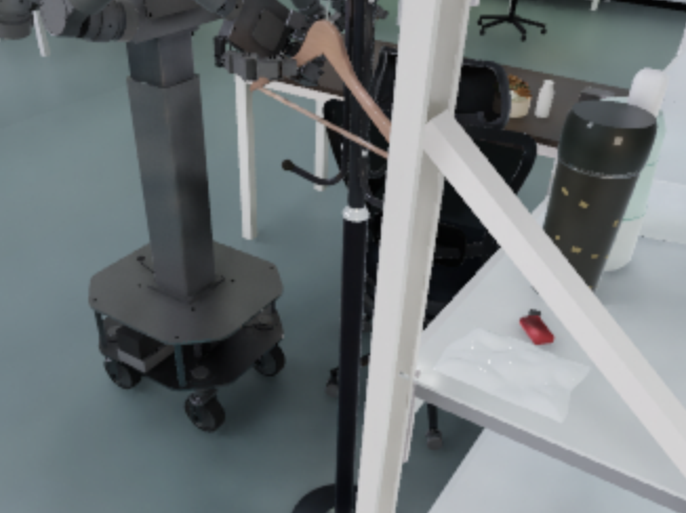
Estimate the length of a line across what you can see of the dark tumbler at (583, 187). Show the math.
Real span ~ 7.6 cm
Endpoints: (553, 175), (629, 205)
Span in pixels = sqrt((629 - 553)**2 + (205 - 175)**2) = 82 px
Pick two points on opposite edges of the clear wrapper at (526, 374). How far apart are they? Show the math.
Real span ~ 11.8 cm
Endpoints: (450, 344), (570, 392)
Span in pixels = sqrt((570 - 450)**2 + (392 - 344)**2) = 129 px
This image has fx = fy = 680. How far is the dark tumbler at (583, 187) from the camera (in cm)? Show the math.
Depth = focal length * real span / span in pixels = 680 * 7.6 / 82 = 63.0 cm
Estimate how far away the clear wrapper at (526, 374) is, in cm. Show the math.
Depth = focal length * real span / span in pixels = 680 * 11.8 / 129 = 62.2 cm
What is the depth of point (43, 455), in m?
2.081
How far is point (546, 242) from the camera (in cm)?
46.4
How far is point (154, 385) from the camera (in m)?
2.345
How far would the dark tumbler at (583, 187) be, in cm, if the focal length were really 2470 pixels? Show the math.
Depth = focal length * real span / span in pixels = 2470 * 7.6 / 82 = 228.9 cm
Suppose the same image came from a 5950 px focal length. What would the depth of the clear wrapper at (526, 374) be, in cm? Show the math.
Depth = focal length * real span / span in pixels = 5950 * 11.8 / 129 = 544.3 cm
